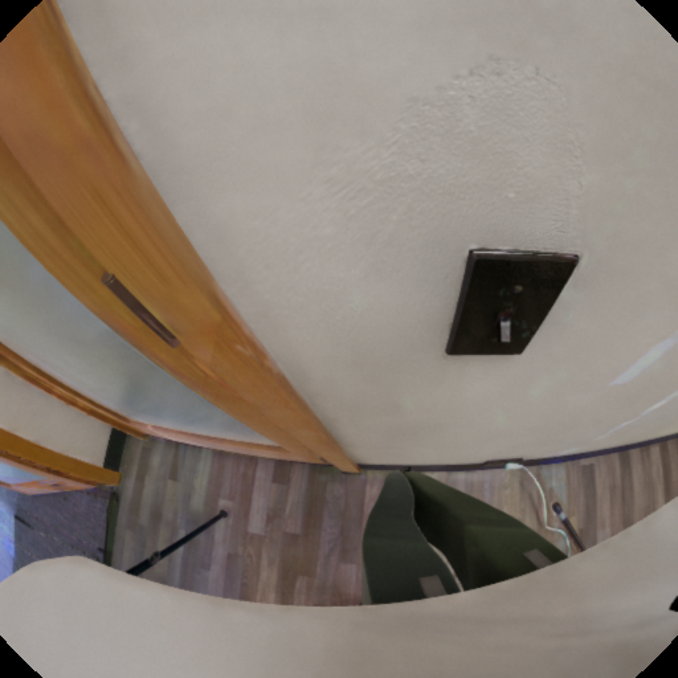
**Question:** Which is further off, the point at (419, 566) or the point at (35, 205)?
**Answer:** the point at (35, 205)

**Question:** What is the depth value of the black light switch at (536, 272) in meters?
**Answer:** 0.146 metres

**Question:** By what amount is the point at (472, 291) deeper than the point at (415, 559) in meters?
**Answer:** 0.107 metres

